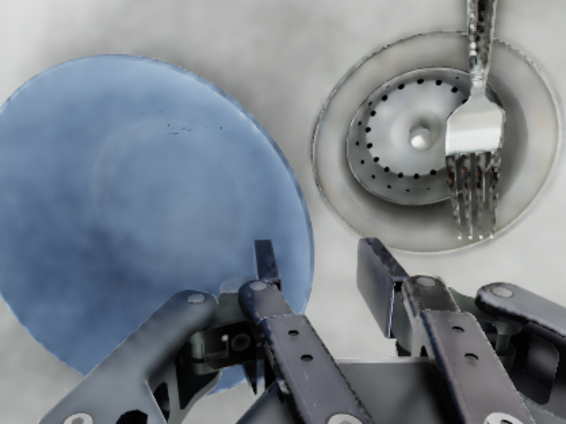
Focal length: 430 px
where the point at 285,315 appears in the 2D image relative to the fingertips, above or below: below
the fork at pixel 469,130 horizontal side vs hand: right
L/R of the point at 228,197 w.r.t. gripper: left
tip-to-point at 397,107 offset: 2.3 inches to the right, 2.0 inches up and 3.7 inches forward
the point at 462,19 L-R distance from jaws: 2.9 inches to the right
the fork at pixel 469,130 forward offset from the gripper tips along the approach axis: 2.7 inches
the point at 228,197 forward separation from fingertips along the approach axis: 3.1 inches
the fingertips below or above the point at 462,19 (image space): below
